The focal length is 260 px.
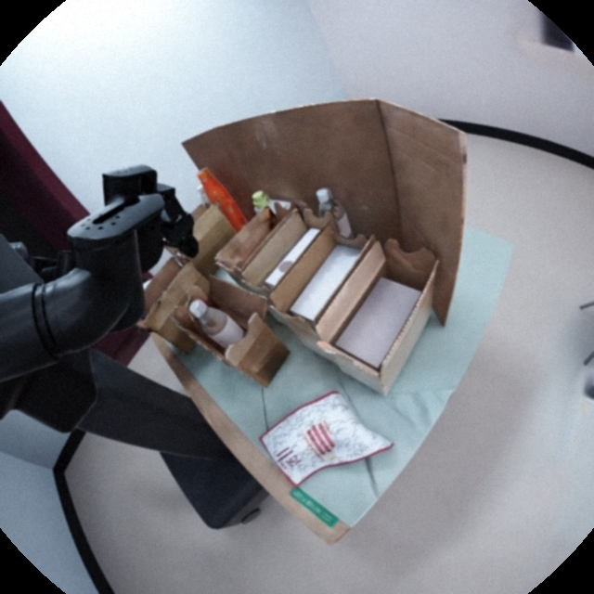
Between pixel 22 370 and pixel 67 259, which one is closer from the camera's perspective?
pixel 22 370

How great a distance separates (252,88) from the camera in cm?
157.6

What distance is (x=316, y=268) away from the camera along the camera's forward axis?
1.751 feet

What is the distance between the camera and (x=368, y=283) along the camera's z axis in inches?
18.52

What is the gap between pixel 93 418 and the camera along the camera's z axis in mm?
371

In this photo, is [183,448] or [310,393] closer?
[310,393]

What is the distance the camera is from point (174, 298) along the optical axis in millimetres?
651

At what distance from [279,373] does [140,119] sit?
1669 millimetres

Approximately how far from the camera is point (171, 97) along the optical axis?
3.933 ft

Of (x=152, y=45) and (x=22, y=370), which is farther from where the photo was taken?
(x=152, y=45)

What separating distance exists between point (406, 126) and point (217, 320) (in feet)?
1.589

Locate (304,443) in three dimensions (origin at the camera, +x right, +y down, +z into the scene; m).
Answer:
(0.014, 0.265, 0.420)

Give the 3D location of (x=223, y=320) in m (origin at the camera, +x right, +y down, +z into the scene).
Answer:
(-0.152, 0.049, 0.518)

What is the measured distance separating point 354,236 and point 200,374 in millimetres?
584

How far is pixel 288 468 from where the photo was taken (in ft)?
1.389

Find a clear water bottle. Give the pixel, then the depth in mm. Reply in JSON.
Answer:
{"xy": [224, 326], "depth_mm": 519}

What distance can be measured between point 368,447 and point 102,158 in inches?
70.86

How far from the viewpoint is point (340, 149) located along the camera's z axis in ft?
1.572
